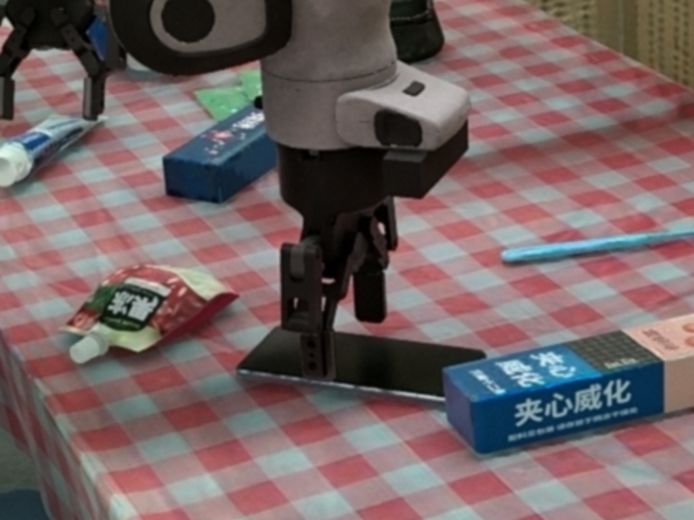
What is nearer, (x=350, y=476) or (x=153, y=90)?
(x=350, y=476)

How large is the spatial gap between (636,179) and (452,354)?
1.185 ft

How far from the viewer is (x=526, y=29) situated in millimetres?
2043

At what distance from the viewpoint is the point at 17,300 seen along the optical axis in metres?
1.521

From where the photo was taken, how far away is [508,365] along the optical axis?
4.226ft

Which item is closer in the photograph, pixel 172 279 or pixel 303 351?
pixel 303 351

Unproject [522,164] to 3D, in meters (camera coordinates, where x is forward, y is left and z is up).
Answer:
(1.709, -0.150, 0.082)

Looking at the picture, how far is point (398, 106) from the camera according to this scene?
1.245 metres

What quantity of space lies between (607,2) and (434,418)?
1.342m

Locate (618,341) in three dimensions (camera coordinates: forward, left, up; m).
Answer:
(1.308, -0.178, -0.054)

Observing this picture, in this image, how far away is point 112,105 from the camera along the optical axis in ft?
6.264

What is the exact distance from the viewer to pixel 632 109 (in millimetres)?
1814

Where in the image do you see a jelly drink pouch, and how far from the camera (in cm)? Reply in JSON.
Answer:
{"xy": [175, 295], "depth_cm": 144.3}

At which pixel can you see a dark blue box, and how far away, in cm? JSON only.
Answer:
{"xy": [212, 179], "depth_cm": 165.6}

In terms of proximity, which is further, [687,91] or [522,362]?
[687,91]

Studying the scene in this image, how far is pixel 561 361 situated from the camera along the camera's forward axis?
128.9cm

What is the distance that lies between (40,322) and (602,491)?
1.557ft

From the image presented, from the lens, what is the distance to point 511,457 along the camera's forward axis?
126.1 cm

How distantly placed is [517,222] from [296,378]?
0.314m
